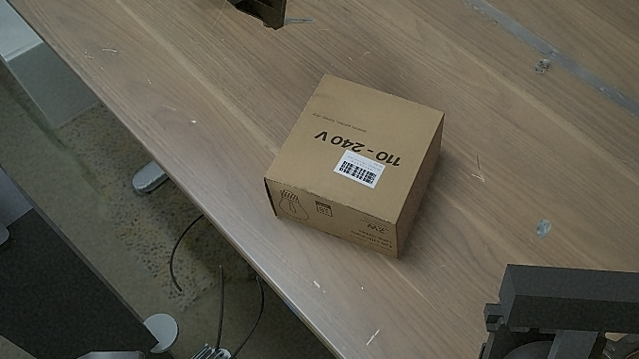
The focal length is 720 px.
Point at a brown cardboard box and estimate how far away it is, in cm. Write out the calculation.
Pixel: (361, 134)
Edge pixels: (327, 233), (378, 90)
Apparent size = sqrt((378 - 327)^2 + (233 - 90)^2) = 152 px
Actual size: about 17.3 cm
Depth = focal length * actual size / apparent size = 720 * 17.3 / 152 = 81.9 cm
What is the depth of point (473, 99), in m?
0.917
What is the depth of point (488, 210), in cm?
83.5
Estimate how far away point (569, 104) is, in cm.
90.8
